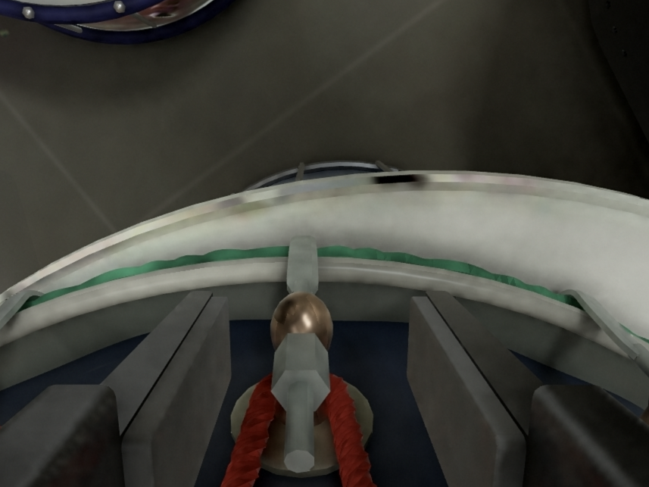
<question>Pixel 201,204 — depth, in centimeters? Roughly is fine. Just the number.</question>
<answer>16</answer>
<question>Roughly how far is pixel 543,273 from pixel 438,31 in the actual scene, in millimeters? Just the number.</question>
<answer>507</answer>
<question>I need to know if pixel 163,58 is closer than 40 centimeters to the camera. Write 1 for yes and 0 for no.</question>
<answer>0</answer>
